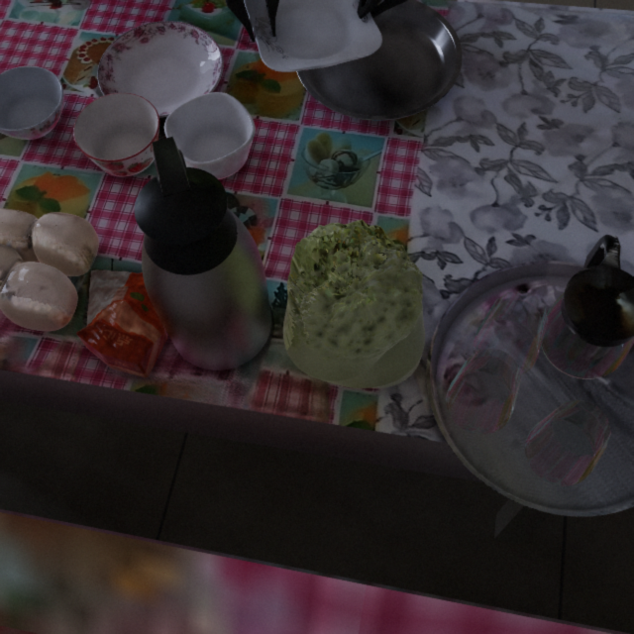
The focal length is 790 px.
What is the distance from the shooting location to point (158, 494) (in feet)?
5.351

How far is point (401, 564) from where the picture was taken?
5.096ft

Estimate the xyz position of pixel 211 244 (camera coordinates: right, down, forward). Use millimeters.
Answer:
(-100, -69, 747)

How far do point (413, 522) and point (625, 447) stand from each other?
767 millimetres

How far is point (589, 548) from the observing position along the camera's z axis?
1.554 m

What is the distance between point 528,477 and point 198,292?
0.417 m

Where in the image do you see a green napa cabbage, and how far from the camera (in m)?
(357, 271), 0.751 m

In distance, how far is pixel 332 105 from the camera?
1.077 metres

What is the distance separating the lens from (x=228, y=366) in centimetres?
93.4

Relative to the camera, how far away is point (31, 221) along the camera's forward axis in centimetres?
97.3

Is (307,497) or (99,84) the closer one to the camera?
(99,84)

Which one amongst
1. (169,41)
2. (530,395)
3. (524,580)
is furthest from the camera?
(524,580)

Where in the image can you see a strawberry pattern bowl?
(111,129)

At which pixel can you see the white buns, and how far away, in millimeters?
(52, 239), 952 millimeters

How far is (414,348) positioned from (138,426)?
0.988 metres

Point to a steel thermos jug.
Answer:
(229,279)

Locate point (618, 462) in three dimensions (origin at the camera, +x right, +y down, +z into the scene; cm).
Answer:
(33.7, 16.2, 87.8)

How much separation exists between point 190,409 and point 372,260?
0.334 meters

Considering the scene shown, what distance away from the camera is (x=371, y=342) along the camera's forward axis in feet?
2.447

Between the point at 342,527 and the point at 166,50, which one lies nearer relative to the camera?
the point at 166,50

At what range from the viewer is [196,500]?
63.89 inches
